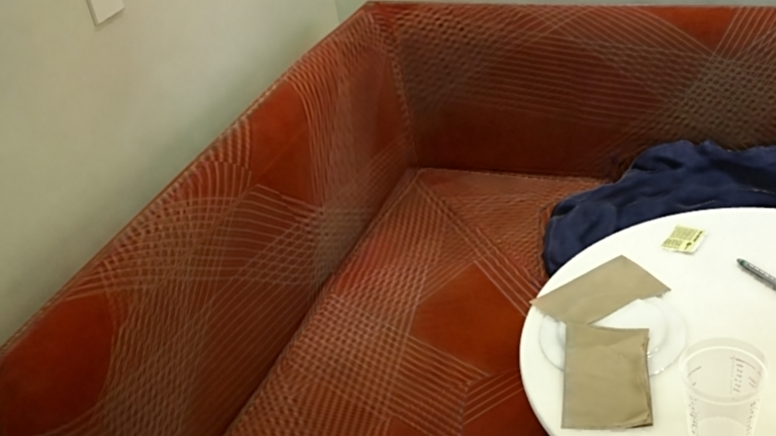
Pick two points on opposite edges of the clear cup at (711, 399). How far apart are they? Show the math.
Real size: about 7.8 cm
Endpoints: (685, 399), (760, 399)
Apparent size = 760 - 685 = 75 px
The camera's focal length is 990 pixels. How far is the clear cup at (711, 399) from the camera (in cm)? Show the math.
Depth = focal length * real size / apparent size = 990 * 7.8 / 75 = 103.0 cm
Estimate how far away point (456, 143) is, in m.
2.221
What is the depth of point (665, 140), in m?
2.074
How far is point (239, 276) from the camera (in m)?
1.625
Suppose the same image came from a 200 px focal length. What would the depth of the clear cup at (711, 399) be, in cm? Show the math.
Depth = focal length * real size / apparent size = 200 * 7.8 / 75 = 20.8 cm
